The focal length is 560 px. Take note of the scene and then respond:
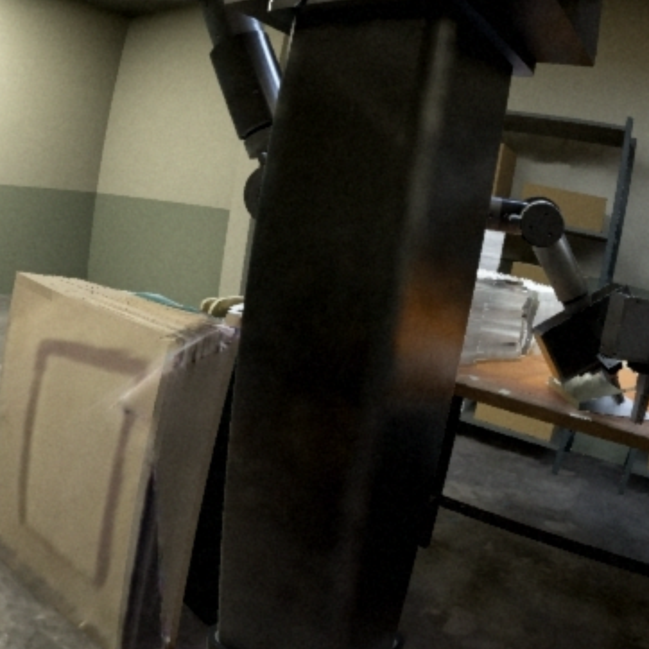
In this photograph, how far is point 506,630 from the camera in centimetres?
153.7

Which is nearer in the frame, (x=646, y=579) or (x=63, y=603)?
(x=63, y=603)

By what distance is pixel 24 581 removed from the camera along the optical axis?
56.07 inches

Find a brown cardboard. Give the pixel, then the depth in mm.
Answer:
(128,413), 1232 mm

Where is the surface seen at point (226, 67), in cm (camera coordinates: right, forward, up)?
(-12.8, 64.3, 32.0)

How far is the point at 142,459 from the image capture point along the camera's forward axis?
119.5 cm

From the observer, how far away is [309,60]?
0.384 m

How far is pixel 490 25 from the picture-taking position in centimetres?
34.1

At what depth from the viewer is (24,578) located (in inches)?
56.28

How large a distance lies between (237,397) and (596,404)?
1.817ft

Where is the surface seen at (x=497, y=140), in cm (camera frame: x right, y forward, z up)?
(13.8, 42.2, 15.1)

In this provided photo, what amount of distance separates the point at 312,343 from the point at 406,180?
0.428ft

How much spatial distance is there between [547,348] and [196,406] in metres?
0.788

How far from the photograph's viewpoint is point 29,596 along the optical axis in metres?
1.370

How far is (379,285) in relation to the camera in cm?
35.8

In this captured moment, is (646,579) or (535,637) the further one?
(646,579)

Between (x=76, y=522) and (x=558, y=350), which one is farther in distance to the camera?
(x=76, y=522)

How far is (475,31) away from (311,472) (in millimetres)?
344
